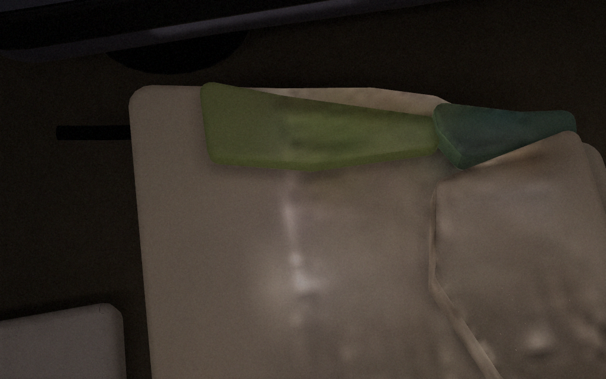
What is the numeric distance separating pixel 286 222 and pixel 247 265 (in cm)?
2.9

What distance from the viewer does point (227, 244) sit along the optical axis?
0.341m

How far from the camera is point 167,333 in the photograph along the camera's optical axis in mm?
324

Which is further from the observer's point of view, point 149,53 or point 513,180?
point 149,53

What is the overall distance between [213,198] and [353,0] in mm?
156

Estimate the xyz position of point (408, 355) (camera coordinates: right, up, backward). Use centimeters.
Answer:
(4.9, -7.7, -31.5)

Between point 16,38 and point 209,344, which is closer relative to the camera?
point 209,344

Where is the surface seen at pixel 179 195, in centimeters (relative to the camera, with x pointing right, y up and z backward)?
(-6.4, -0.3, -35.3)

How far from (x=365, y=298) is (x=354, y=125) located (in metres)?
0.089

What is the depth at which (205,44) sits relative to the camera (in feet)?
1.736

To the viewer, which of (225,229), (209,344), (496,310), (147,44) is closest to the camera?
(496,310)

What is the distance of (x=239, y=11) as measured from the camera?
0.401 meters

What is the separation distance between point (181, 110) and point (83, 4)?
81 mm

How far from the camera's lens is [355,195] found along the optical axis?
0.350 m

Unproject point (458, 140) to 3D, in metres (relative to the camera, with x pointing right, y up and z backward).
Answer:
(0.078, 0.025, -0.340)

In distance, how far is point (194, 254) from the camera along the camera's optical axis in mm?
340

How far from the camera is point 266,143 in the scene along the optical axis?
349mm

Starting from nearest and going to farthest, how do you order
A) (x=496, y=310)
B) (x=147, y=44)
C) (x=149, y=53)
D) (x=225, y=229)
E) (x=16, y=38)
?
(x=496, y=310)
(x=225, y=229)
(x=16, y=38)
(x=147, y=44)
(x=149, y=53)

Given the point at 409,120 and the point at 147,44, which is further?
the point at 147,44

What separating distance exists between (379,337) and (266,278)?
6.2 centimetres

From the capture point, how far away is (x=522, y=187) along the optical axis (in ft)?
1.052

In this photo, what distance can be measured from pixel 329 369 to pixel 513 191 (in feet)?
0.392

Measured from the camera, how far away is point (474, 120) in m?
0.344
